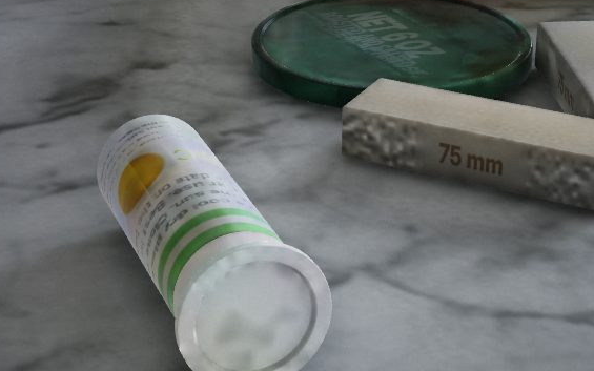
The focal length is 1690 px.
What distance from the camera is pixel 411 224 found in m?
0.42

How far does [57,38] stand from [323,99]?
10.1 centimetres

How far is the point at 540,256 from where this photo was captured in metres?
0.41

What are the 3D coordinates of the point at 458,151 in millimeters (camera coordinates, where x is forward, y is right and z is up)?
(440, 42, 9)

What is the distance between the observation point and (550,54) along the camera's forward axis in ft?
1.64

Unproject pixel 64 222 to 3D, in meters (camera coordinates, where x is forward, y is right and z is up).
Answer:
(0.422, -0.058, -0.009)

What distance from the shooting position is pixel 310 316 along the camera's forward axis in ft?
1.15

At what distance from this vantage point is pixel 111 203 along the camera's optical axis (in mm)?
400

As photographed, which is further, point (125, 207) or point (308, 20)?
point (308, 20)

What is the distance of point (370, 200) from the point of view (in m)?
0.43

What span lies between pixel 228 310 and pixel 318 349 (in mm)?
32

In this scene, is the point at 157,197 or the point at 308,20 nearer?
the point at 157,197

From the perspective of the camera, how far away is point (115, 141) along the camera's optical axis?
0.41 m

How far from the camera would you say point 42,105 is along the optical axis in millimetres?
490

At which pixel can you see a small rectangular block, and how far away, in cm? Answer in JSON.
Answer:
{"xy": [589, 166], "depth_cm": 42.5}

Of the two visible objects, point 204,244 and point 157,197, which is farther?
point 157,197

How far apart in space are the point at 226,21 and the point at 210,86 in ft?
0.19

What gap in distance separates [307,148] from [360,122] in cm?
2.0

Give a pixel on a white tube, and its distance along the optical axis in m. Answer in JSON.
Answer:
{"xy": [154, 212], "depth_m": 0.372}
